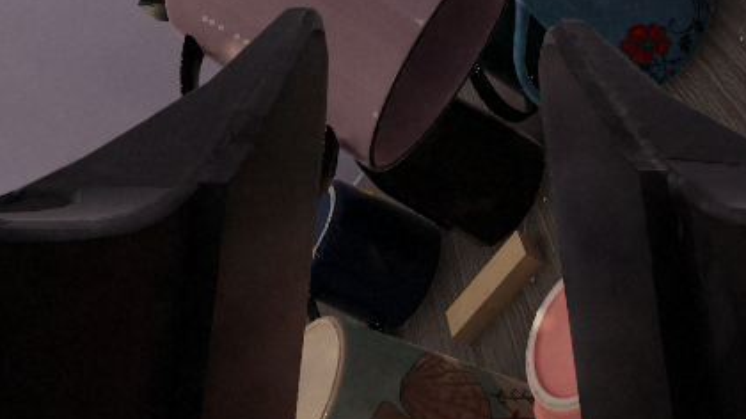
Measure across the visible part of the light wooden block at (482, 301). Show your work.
Actual size ≈ 7.9 cm
Edges: (452, 337), (534, 241)
Size in the image = √((534 - 452)² + (337 - 241)²) = 126 px
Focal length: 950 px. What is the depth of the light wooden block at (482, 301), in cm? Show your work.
Distance from the camera = focal length × actual size / size in the image = 950 × 7.9 / 126 = 59.6 cm
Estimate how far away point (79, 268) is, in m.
0.055
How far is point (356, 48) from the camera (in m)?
0.276
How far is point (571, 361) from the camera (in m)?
0.348
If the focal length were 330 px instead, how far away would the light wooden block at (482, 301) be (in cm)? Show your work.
Distance from the camera = focal length × actual size / size in the image = 330 × 7.9 / 126 = 20.7 cm
